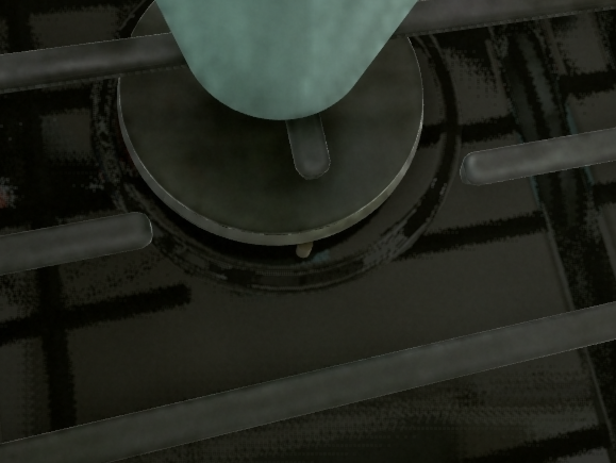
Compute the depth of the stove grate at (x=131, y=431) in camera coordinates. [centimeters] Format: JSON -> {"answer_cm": 16.9}
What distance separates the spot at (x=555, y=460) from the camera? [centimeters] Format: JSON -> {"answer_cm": 23.9}
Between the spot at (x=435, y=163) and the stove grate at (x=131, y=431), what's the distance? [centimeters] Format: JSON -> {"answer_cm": 14.6}
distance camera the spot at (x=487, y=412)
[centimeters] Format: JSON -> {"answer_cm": 24.0}
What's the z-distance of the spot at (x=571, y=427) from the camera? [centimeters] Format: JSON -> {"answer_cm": 24.1}
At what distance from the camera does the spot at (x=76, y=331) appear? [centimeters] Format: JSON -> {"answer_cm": 23.5}
